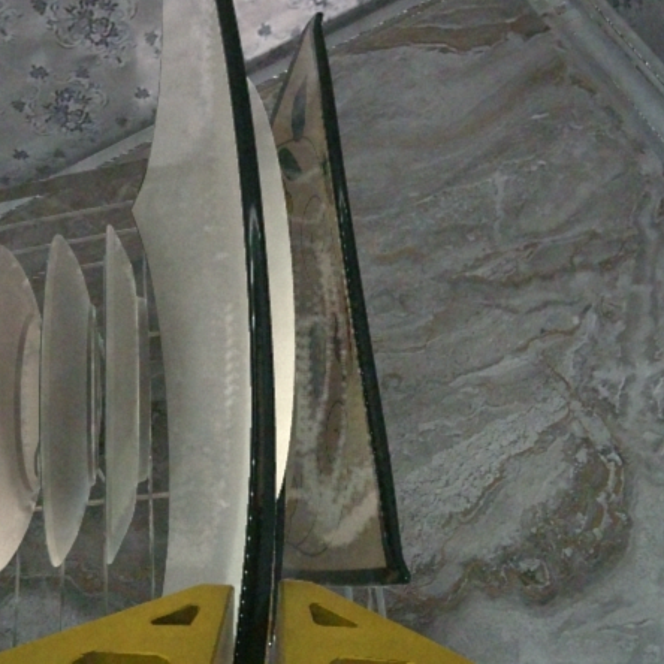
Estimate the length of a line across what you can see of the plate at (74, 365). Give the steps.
Actual size ≈ 15.7 cm
Edge pixels: (68, 244), (68, 552)
Size in pixels = 552 - 244 = 308 px
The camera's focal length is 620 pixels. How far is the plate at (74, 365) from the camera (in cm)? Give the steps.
Distance = focal length × actual size / size in pixels = 620 × 15.7 / 308 = 31.6 cm
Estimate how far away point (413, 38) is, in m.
0.49
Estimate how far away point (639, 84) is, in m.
0.49
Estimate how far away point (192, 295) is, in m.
0.26
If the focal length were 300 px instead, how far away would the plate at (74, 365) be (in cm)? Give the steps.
Distance = focal length × actual size / size in pixels = 300 × 15.7 / 308 = 15.3 cm
